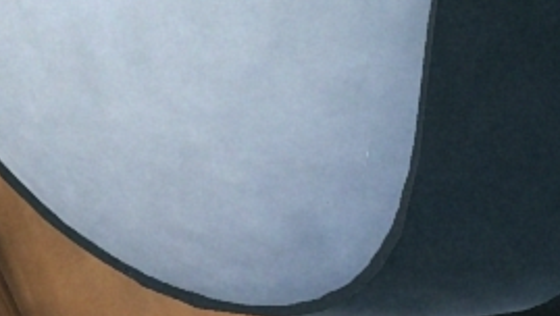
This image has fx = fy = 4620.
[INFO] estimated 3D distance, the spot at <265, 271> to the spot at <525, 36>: 49 mm
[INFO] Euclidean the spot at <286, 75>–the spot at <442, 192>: 23 mm
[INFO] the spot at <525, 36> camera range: 485 mm
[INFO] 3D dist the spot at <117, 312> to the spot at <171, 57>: 314 mm
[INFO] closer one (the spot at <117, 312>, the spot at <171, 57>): The spot at <171, 57>
